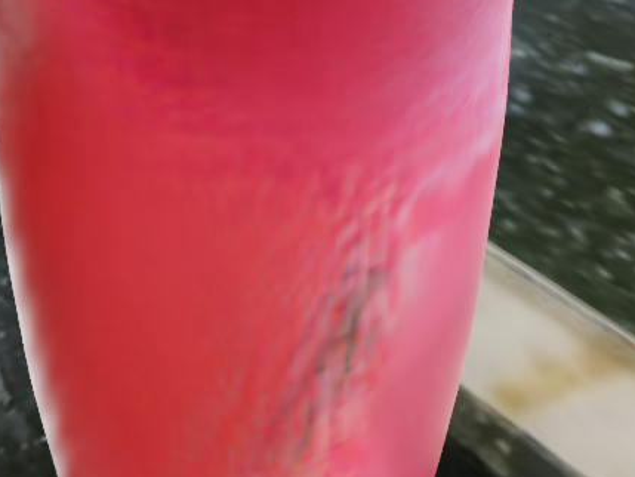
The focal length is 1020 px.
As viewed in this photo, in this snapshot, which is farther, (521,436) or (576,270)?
(521,436)

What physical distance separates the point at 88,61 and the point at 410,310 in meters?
0.033

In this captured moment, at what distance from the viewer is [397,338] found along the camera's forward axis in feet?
0.281

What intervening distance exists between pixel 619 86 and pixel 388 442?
189 millimetres

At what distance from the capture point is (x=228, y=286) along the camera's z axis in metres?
0.079

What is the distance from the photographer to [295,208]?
0.078 m

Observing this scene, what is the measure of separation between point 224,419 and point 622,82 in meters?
0.199

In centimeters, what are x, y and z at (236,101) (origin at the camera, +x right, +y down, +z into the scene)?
(-0.6, -1.0, 7.2)

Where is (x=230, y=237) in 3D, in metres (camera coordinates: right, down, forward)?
(-0.007, 0.000, 0.078)

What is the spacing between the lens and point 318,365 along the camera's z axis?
0.270 feet

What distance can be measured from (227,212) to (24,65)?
19 mm

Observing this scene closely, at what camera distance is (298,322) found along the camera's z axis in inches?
3.17

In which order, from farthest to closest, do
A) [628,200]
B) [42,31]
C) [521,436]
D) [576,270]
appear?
[521,436], [576,270], [628,200], [42,31]

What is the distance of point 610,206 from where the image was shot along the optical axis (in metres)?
0.282

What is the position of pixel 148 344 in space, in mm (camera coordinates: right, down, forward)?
(-13, 8, 81)

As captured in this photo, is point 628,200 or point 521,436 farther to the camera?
point 521,436

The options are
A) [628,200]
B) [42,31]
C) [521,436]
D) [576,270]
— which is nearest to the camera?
[42,31]

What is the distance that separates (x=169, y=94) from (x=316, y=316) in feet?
0.070

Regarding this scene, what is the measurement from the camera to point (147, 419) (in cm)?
8.4

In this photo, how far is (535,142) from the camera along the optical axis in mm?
289

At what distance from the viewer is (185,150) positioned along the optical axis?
0.075m
